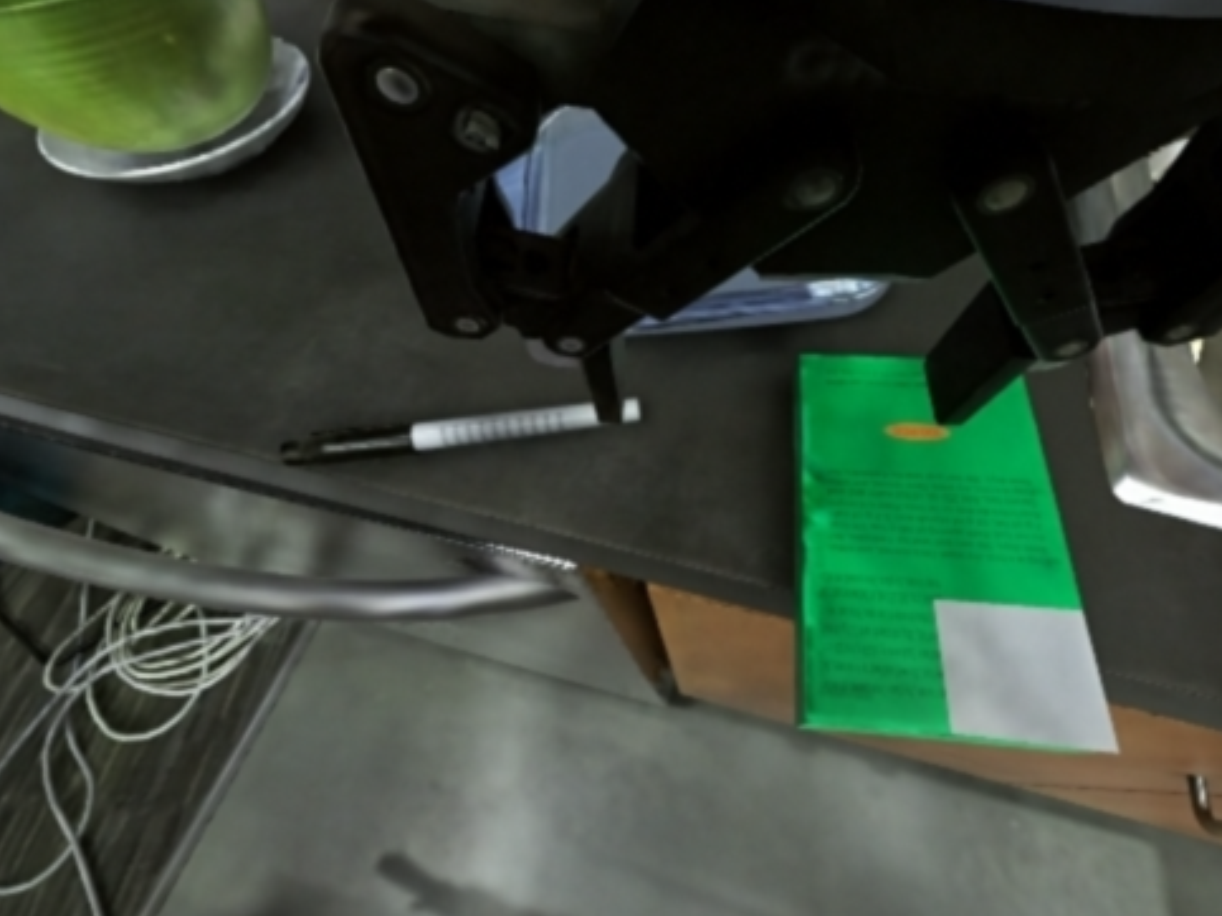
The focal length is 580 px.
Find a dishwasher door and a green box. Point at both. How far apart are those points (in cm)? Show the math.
Dishwasher door: at (249, 578), depth ≈ 28.4 cm
Green box: at (879, 555), depth ≈ 18.1 cm
Difference across the image ≈ 27.8 cm
Depth difference = 28.4 - 18.1 = 10.3 cm
Straight-line distance = √(difference across the image² + depth difference²) = √(27.8² + 10.3²) = 29.6 cm
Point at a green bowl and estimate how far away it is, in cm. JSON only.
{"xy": [183, 18], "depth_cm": 25.9}
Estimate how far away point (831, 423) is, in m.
0.21
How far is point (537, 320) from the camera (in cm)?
11.6
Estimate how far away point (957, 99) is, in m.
0.07
